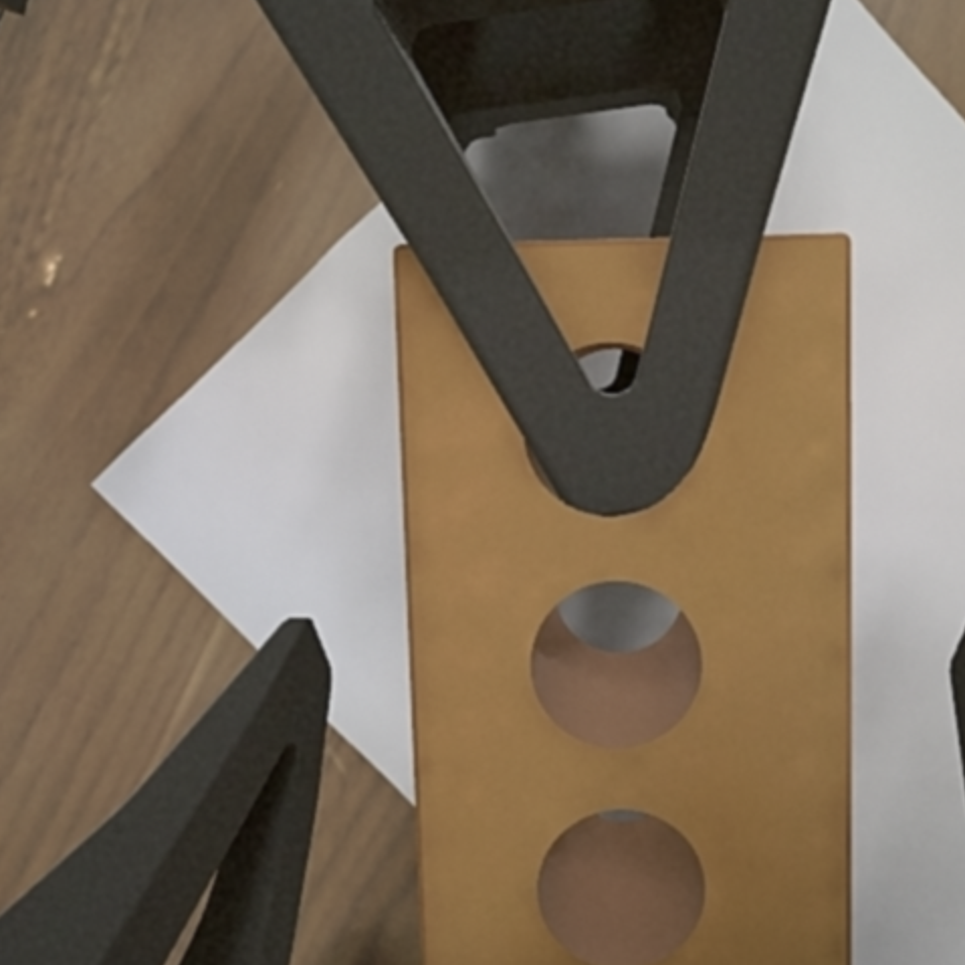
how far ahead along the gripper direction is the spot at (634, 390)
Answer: around 1.1 centimeters
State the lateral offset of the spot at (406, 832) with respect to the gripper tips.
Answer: left by 5.8 centimeters
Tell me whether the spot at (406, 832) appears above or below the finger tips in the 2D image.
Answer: below
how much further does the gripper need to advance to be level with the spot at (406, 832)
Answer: around 3.4 centimeters
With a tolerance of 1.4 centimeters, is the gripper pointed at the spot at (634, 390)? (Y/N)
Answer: N
